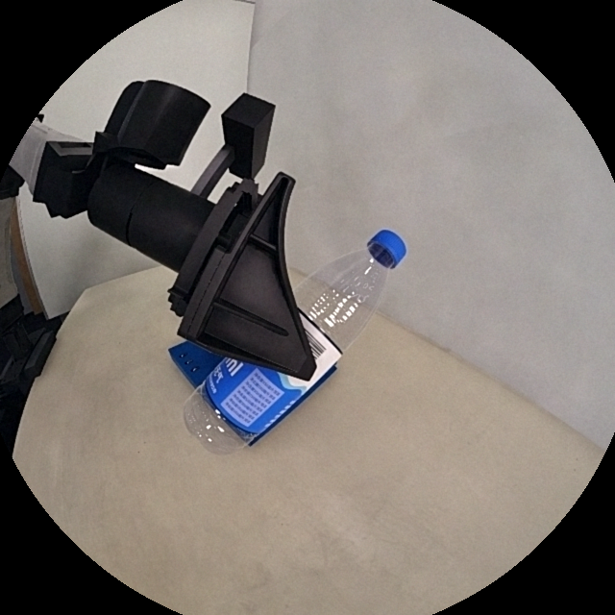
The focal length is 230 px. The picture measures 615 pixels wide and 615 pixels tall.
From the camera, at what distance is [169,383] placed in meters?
0.255

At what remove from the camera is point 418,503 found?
0.432 ft

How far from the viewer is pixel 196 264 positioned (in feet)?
0.379

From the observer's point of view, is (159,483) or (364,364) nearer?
(159,483)

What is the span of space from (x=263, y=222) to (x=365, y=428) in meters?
0.216

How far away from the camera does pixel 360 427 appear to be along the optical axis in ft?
0.704

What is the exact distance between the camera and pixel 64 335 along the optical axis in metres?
0.314

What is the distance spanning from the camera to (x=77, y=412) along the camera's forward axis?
0.572ft

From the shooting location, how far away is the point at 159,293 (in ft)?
1.657

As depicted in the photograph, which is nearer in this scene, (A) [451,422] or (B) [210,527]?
(B) [210,527]

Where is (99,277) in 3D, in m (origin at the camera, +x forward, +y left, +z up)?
(0.580, 0.752, 0.109)

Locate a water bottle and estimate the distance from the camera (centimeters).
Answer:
(208, 415), 13.7 centimeters

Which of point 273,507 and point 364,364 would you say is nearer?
point 273,507

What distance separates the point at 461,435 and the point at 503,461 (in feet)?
0.213

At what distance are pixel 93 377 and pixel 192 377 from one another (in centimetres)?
20.2

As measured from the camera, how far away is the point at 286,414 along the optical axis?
228mm

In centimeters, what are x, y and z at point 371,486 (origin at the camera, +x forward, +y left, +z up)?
(15.4, -5.7, -15.9)

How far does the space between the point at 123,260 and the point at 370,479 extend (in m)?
0.912
